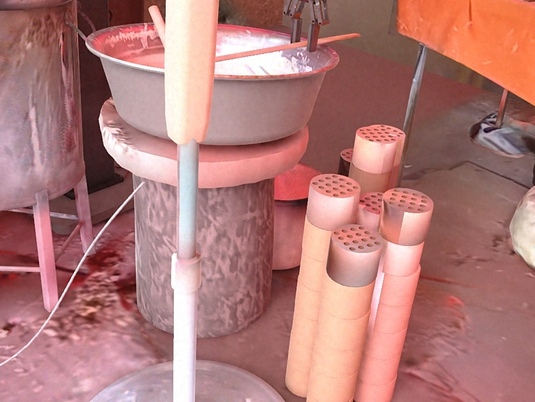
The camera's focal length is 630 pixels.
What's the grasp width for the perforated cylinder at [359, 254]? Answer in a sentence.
To fit around the perforated cylinder at [359, 254], the fingers should spread 0.3 ft.
